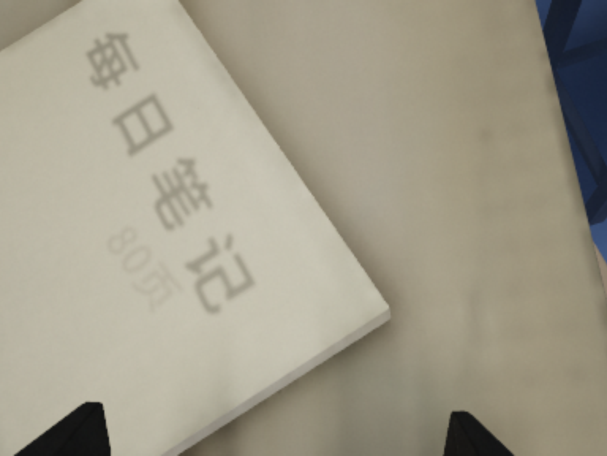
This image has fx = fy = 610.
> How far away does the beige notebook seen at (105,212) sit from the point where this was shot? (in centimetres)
The depth is 23.2 cm.
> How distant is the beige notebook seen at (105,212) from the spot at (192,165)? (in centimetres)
That's roughly 3.8 cm.
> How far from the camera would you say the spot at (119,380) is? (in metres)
Maybe 0.208 m.
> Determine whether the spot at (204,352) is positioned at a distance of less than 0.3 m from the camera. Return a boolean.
true
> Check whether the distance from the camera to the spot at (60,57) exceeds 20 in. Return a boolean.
false
